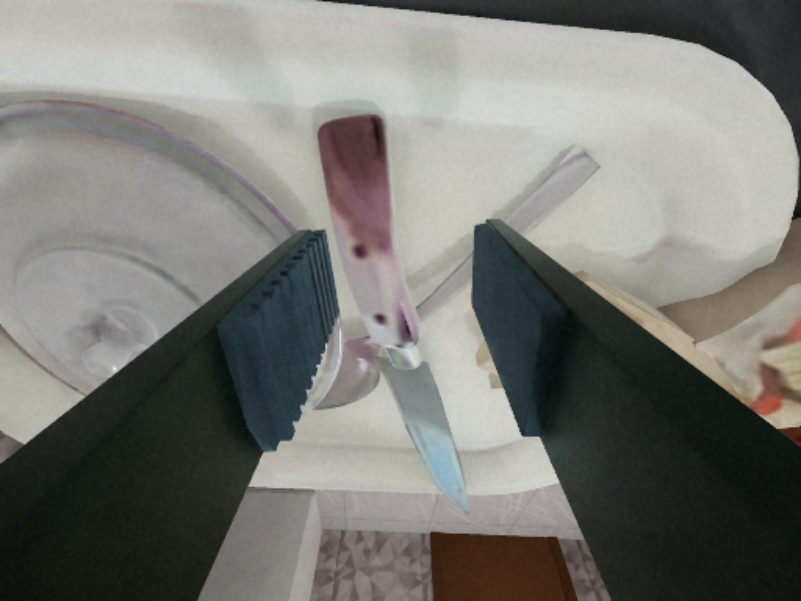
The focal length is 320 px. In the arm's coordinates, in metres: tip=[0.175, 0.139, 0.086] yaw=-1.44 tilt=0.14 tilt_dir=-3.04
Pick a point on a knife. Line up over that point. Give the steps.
Knife: at (359, 230)
Going straight down, the gripper lands at: (401, 212)
Gap right in the image: about -0.014 m
Gap up in the image: about 0.002 m
Image right, in the arm's axes = (cos(yaw), sin(yaw)) = (cos(-1.44), sin(-1.44)) = (0.130, -0.991)
Image up, in the arm's axes = (-sin(yaw), cos(yaw)) = (0.991, 0.130)
Move = gap right * image right + gap up * image up = -0.014 * (0.130, -0.991) + 0.002 * (0.991, 0.130) = (0.000, 0.014) m
Goal = tip + move = (0.175, 0.139) + (0.000, 0.014) = (0.175, 0.153) m
Distance to move = sqrt(0.000^2 + 0.014^2) = 0.014 m
Lined up to begin with (within 0.02 m)? 0.014 < 0.02, so yes
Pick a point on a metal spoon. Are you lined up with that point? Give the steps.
Metal spoon: at (534, 213)
Going straight down, the gripper lands at: (401, 212)
Gap right in the image: about 0.047 m
Gap up in the image: about -0.002 m
Image right, in the arm's axes = (cos(yaw), sin(yaw)) = (cos(-1.44), sin(-1.44)) = (0.130, -0.991)
Image up, in the arm's axes = (-sin(yaw), cos(yaw)) = (0.991, 0.130)
Move = gap right * image right + gap up * image up = 0.047 * (0.130, -0.991) + (-0.002) * (0.991, 0.130) = (0.004, -0.047) m
Goal = tip + move = (0.175, 0.139) + (0.004, -0.047) = (0.179, 0.092) m
Distance to move = sqrt(0.004^2 + (-0.047)^2) = 0.047 m
Lined up (within 0.02 m)? 0.047 >= 0.02, so no
